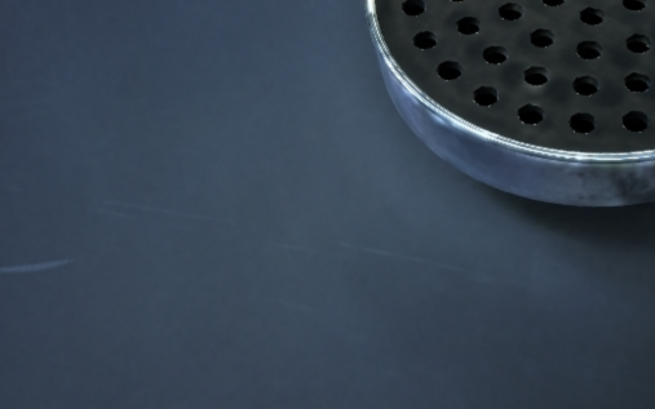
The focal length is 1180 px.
Quick sanity check: point [376, 43] more than 470 millimetres out from the camera? Reply YES or NO.
Answer: NO.
Quick sanity check: point [124, 330] more than 180 millimetres out from the camera? Reply YES or NO.
Answer: YES.
Quick sanity check: point [395, 372] more than 100 millimetres out from the camera? Reply YES or NO.
Answer: YES.
Quick sanity check: point [561, 381] more than 400 millimetres out from the camera? Reply YES or NO.
Answer: NO.
